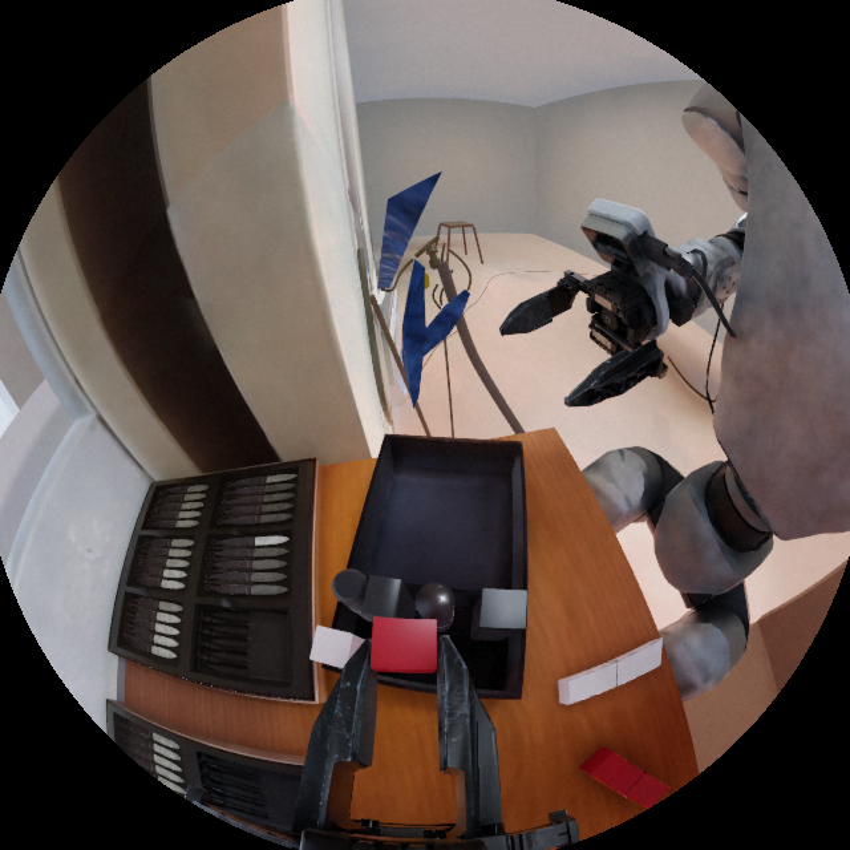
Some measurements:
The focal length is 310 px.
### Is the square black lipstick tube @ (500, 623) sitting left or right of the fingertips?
Right.

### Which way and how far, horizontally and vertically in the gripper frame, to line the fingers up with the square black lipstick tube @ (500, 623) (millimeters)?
46 millimeters right, 36 millimeters down.

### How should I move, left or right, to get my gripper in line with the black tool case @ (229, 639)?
Left.

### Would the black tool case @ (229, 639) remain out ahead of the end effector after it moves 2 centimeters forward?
Yes.

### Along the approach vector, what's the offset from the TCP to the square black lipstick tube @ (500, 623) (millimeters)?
27 millimeters.

